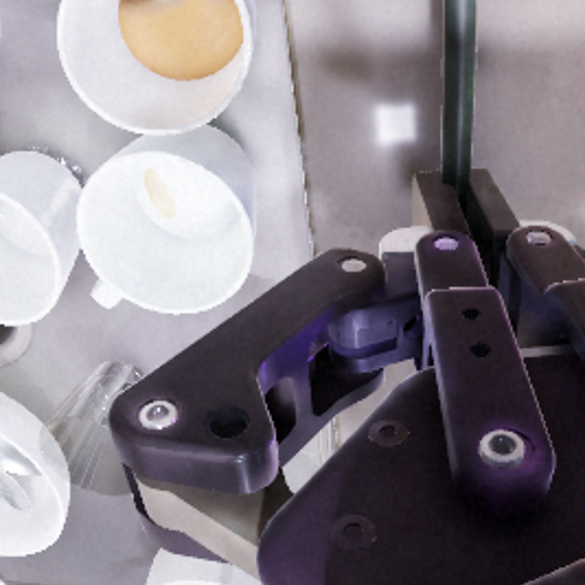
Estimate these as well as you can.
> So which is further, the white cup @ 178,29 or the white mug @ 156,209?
The white mug.
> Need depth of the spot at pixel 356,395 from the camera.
~4.9 in.
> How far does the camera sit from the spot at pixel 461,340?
~3.5 in.
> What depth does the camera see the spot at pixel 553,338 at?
~4.0 in.
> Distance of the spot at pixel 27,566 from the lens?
~24.1 in.
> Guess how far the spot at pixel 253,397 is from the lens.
~3.5 in.
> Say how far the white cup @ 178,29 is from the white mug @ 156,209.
~4.3 in.
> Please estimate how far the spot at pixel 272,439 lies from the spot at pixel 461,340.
~1.1 in.
